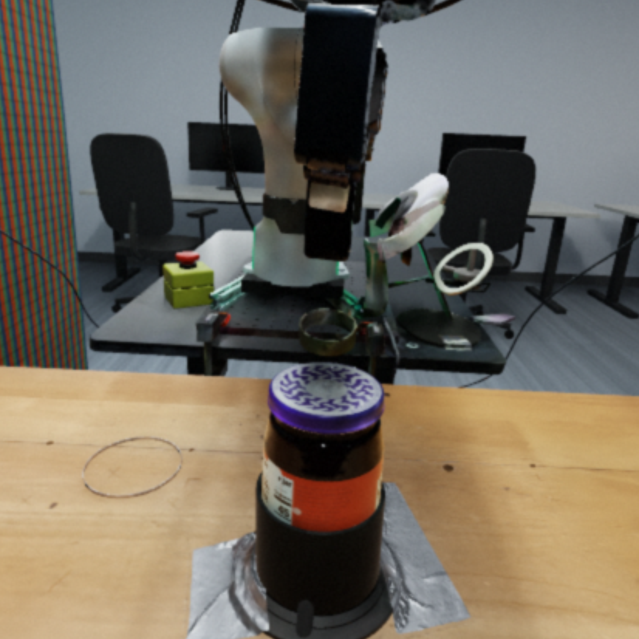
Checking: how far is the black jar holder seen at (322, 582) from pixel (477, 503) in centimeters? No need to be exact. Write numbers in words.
seventeen centimetres
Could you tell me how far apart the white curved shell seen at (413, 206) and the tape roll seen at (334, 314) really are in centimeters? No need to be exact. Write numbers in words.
nineteen centimetres
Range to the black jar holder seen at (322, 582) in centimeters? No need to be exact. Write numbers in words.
twenty-eight centimetres
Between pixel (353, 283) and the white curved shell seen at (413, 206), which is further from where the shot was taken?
pixel (353, 283)
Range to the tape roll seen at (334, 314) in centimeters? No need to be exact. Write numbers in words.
seventy-four centimetres
